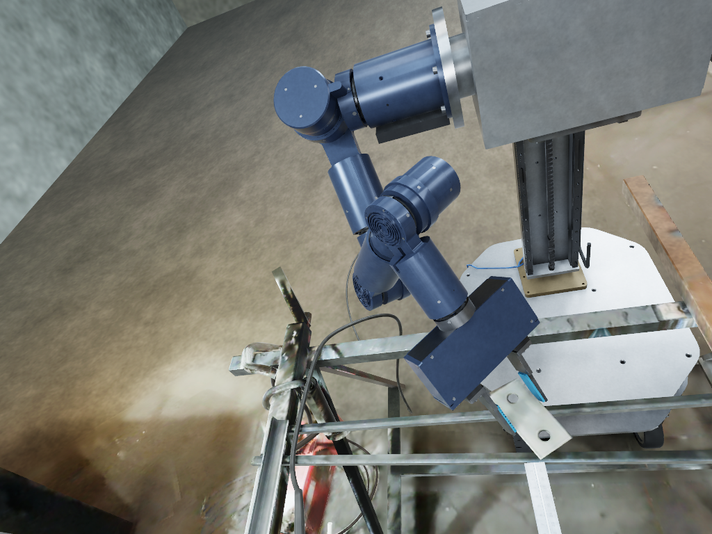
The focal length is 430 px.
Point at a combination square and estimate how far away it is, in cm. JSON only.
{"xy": [539, 475], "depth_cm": 54.2}
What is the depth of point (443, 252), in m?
2.045
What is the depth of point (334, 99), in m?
0.667
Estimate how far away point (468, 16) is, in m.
0.537
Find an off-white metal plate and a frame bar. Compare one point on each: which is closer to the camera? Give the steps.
Off-white metal plate: at (531, 424), depth ≈ 54.9 cm
Frame bar: at (296, 336), depth ≈ 84.9 cm
Compare the depths: 54.9 < 84.9
Answer: off-white metal plate
